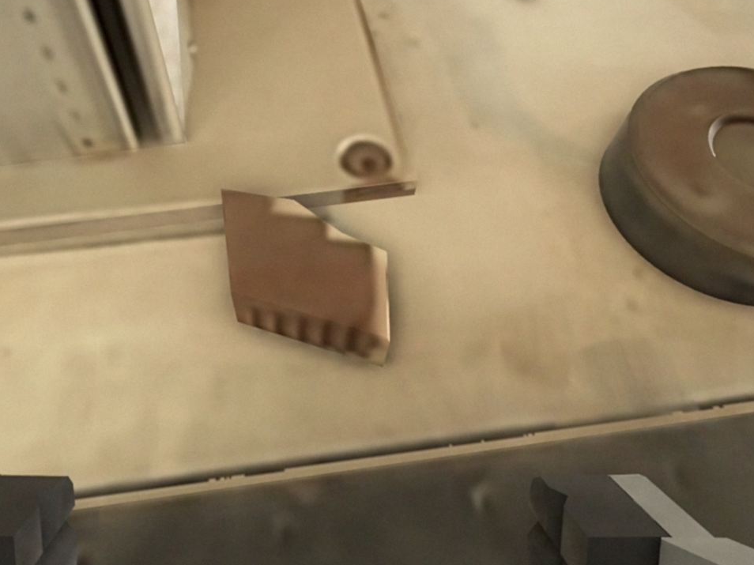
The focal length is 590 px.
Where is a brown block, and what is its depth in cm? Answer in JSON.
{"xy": [329, 309], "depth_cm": 13.6}
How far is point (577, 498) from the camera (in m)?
0.076
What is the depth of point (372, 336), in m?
0.133
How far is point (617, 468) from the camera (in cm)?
12.7
